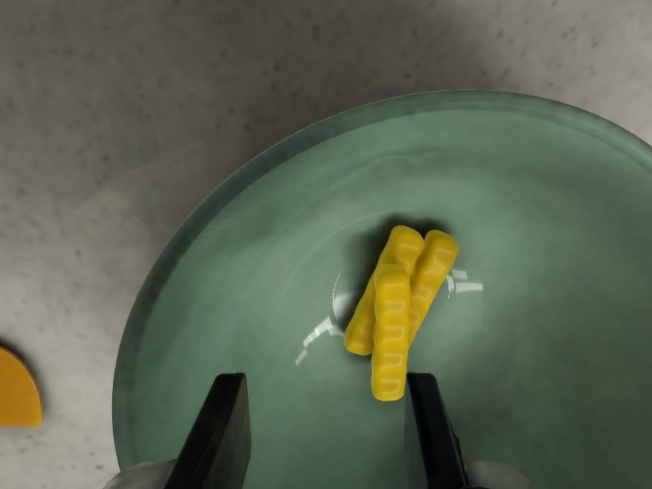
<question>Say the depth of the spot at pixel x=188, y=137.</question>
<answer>Somewhere near 20.0 centimeters.</answer>
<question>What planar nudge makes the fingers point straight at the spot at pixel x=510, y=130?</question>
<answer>The offset is 4.6 centimeters to the right and 5.9 centimeters up.</answer>
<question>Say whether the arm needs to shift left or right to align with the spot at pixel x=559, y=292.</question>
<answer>Hmm, right.</answer>
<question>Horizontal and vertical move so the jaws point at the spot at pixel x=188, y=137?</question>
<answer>That's 5.3 centimeters to the left and 4.9 centimeters up.</answer>
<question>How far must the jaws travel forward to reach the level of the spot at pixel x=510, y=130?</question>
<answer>3.5 centimeters along the approach axis.</answer>
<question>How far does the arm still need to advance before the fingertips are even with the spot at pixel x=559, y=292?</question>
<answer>About 7.7 centimeters, forward only.</answer>
